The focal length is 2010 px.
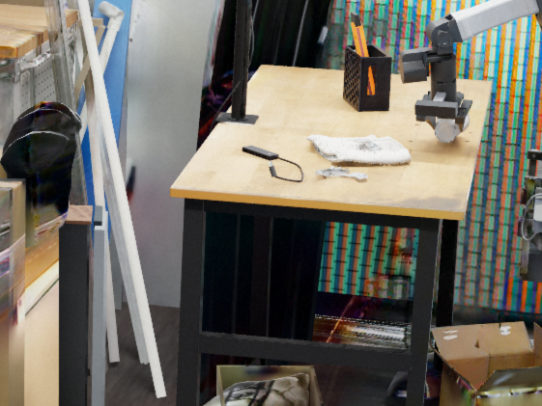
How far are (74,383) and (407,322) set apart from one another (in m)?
1.228

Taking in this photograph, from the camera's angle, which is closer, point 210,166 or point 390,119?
point 210,166

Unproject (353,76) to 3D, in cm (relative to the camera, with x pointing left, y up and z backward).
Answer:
(-19.7, 30.3, -481.1)

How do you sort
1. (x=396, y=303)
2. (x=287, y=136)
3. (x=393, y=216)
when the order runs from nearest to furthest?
(x=393, y=216) → (x=287, y=136) → (x=396, y=303)

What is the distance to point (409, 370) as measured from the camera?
418.4 centimetres

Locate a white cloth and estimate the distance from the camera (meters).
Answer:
[332,153], 4.328 meters

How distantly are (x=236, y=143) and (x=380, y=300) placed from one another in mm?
1293

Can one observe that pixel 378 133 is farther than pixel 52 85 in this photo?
No

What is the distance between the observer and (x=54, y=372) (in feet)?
15.127

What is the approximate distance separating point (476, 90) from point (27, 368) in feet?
4.414

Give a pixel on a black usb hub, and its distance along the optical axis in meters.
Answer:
[253, 151], 4.361 meters

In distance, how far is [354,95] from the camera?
4809 mm

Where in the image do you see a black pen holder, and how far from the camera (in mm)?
(359, 99), 4770 mm

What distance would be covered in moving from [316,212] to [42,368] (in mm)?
861

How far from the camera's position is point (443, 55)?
14.392 ft

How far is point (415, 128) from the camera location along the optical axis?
464.8 cm

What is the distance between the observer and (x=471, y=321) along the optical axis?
5.588 meters

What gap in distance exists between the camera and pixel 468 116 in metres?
4.567

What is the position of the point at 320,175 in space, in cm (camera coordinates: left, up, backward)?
(-10.4, 5.9, -423.5)

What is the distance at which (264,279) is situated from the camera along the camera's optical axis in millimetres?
5311
